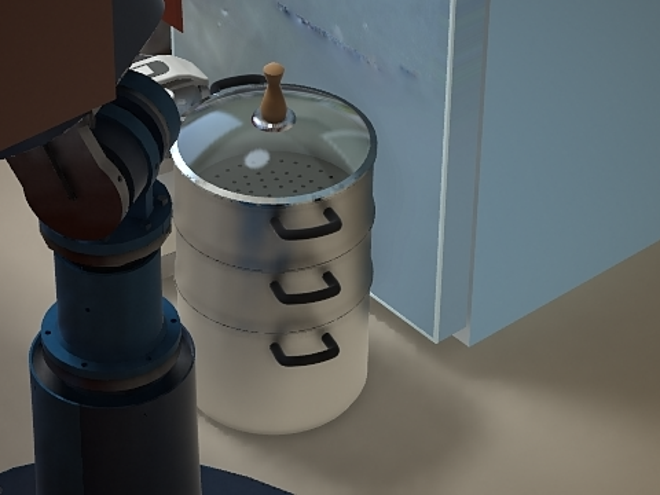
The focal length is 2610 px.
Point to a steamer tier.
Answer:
(334, 286)

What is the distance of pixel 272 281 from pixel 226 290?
66 mm

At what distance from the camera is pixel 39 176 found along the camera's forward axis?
2343 mm

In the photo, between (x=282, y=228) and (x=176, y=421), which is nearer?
(x=176, y=421)

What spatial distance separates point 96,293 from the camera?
2432 millimetres

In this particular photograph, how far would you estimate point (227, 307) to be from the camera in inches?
129.23

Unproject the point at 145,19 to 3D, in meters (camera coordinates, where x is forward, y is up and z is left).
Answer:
(2.340, 0.204, 0.166)

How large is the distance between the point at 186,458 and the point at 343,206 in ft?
2.316

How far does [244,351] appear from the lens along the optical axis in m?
3.316

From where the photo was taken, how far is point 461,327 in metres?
3.518

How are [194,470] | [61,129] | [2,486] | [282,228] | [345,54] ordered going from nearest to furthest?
[61,129], [194,470], [2,486], [282,228], [345,54]

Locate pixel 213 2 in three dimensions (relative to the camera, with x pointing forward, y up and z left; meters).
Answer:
(3.587, 0.338, 0.160)

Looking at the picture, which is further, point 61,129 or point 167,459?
point 167,459

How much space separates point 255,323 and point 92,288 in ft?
2.839

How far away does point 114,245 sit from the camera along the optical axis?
2.384 metres

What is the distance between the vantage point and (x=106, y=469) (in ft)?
8.289

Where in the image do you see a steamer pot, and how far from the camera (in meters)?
[325,369], 3.354 meters

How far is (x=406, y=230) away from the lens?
3.443 meters

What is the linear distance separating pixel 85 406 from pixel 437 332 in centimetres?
107.3
